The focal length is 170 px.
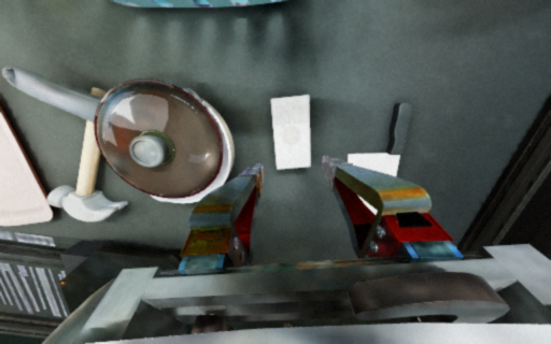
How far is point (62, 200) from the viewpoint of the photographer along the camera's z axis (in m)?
0.196

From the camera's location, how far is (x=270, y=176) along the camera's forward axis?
8.05 inches

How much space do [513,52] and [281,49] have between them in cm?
22.1

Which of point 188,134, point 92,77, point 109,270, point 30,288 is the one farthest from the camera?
point 30,288

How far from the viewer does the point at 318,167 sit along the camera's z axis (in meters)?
0.199

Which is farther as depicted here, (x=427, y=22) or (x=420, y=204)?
(x=427, y=22)

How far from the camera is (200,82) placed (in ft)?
0.569

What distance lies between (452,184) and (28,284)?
0.657m

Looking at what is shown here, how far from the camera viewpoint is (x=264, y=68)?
0.551 feet

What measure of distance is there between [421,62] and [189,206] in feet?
1.002

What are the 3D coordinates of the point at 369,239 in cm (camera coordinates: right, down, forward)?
(4.8, 3.4, 8.5)

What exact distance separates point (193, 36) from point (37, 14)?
15.0cm

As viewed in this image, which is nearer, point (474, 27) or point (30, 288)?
point (474, 27)

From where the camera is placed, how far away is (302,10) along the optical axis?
152 millimetres

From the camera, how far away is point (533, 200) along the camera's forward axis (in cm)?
18.8

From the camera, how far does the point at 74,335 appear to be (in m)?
0.155

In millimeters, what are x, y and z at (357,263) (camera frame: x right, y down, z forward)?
(30, 34, 60)

